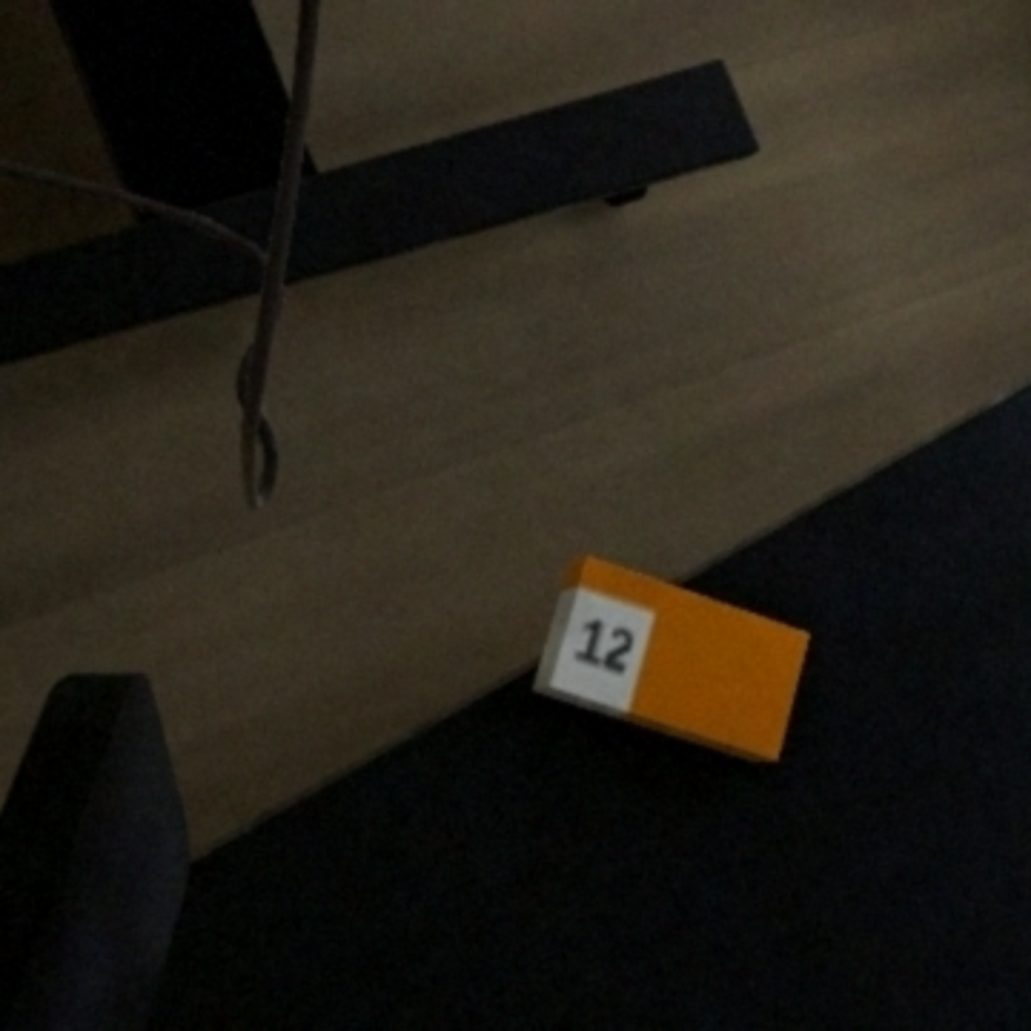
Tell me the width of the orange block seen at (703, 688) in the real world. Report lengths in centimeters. The orange block seen at (703, 688): about 5 centimeters.
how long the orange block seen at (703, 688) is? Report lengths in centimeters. I'd say 10 centimeters.
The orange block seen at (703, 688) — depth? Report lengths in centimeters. Roughly 74 centimeters.
